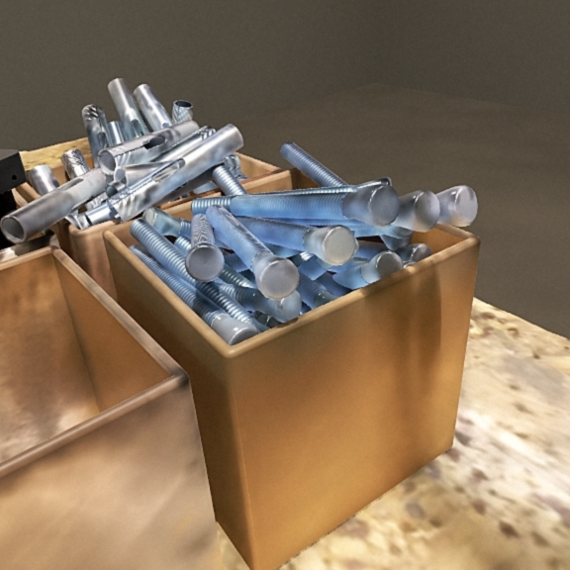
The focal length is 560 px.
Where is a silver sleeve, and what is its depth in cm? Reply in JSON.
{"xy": [69, 202], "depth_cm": 24.8}
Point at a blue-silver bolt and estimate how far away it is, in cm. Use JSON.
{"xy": [376, 205], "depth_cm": 16.2}
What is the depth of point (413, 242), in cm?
23.7
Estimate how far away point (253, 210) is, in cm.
21.9
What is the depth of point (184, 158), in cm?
25.5
